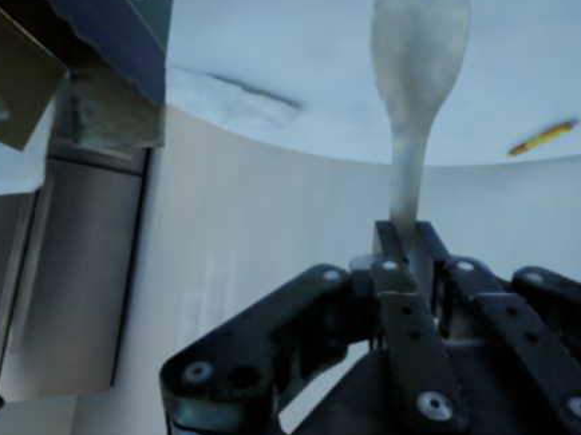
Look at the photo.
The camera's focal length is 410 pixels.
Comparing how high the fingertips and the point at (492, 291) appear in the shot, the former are higher.
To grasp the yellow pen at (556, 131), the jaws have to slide right.
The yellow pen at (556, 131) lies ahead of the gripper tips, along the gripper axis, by 36.3 centimeters.
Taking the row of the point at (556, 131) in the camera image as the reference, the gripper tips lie below it.
